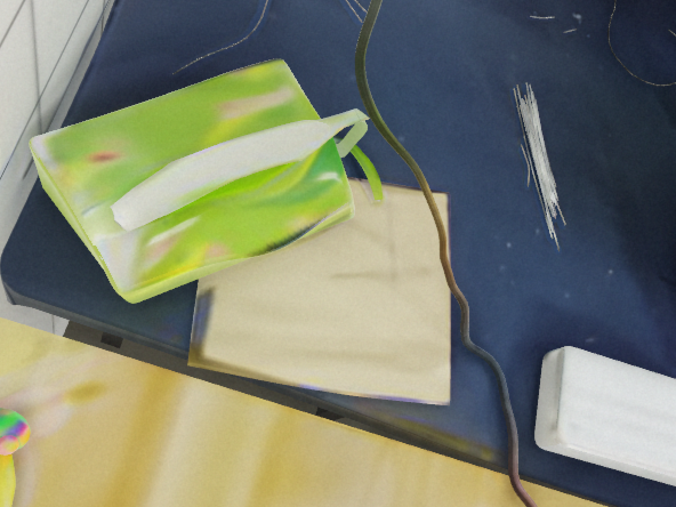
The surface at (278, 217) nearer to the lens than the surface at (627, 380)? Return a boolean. True
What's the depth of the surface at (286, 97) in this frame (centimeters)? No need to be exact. Its depth is about 45 centimeters.
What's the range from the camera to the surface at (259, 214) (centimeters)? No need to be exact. The surface at (259, 214) sits about 43 centimeters away.
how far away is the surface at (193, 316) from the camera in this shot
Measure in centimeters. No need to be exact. 46 centimeters, roughly.
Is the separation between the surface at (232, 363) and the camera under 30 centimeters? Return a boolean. False
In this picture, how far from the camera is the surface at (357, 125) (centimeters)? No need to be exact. The depth is 47 centimeters.
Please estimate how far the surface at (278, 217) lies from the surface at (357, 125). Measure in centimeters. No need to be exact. I get 8 centimeters.
